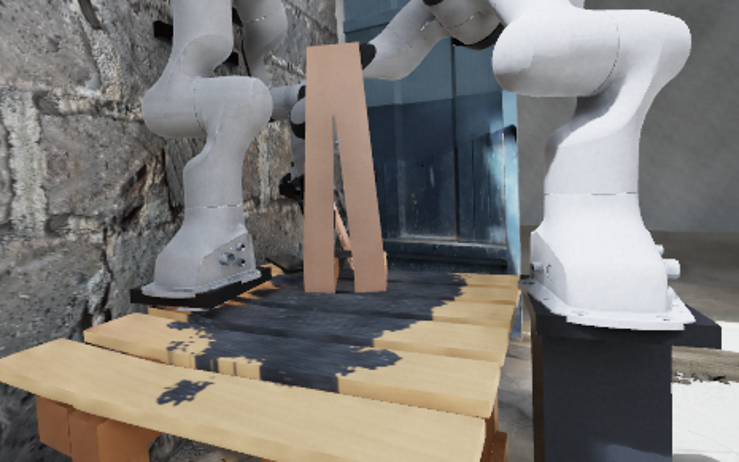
Query: How far is the surface at <564, 204> from me, looking through this camera? Tell me briefly.
Result: 0.573 m or so.
Query: Work out whether the surface at <584, 211> or the surface at <468, 196> is the more distant one. Tell me briefly.
Result: The surface at <468, 196>.
Query: How far away does the surface at <588, 296> sit from the point where this was shot? Tell me briefly.
Result: Around 0.502 m.
